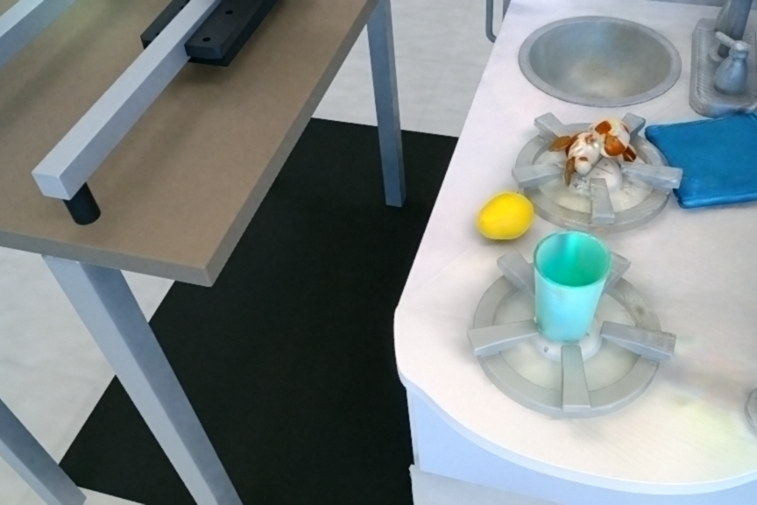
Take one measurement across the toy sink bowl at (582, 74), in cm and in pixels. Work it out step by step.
Actual span ≈ 16.3 cm
Opposite edges: (517, 61), (681, 61)
Span in the image = 681 - 517 = 164 px
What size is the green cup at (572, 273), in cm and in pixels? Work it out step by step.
Actual span ≈ 7.5 cm
Opposite edges: (572, 231), (572, 341)
Span in the image = 341 - 231 = 110 px
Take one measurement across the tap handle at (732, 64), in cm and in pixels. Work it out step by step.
Actual span ≈ 5.1 cm
Opposite edges: (732, 38), (732, 95)
Span in the image = 95 - 38 = 57 px
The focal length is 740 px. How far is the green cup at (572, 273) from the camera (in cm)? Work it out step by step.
Distance = focal length × actual span / span in the image = 740 × 7.5 / 110 = 50.5 cm
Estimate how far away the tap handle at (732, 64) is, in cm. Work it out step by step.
Distance = focal length × actual span / span in the image = 740 × 5.1 / 57 = 66.2 cm
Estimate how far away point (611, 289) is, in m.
0.55
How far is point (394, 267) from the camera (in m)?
1.24
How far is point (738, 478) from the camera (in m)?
0.45
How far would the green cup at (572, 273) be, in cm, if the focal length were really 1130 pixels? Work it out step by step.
Distance = focal length × actual span / span in the image = 1130 × 7.5 / 110 = 77.0 cm
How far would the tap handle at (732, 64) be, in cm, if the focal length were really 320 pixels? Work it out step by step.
Distance = focal length × actual span / span in the image = 320 × 5.1 / 57 = 28.6 cm
